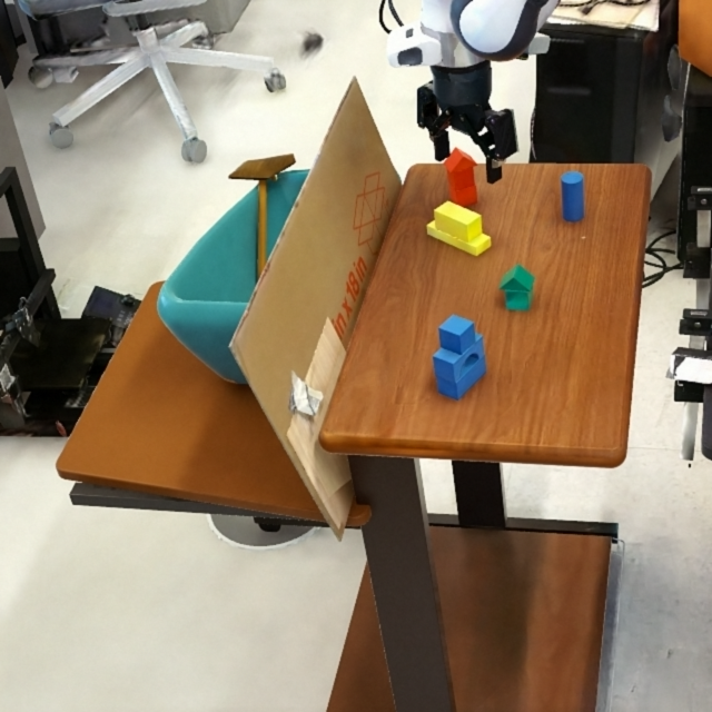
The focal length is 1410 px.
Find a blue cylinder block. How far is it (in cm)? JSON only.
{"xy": [575, 207], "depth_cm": 186.7}
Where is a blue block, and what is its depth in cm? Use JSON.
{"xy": [472, 368], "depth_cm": 162.9}
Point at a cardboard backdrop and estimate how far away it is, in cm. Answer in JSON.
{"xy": [325, 229], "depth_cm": 178.1}
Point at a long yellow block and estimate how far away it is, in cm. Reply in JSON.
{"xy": [475, 246], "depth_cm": 184.0}
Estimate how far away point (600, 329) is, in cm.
169.6
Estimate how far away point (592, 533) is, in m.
2.377
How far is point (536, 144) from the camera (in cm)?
301.8
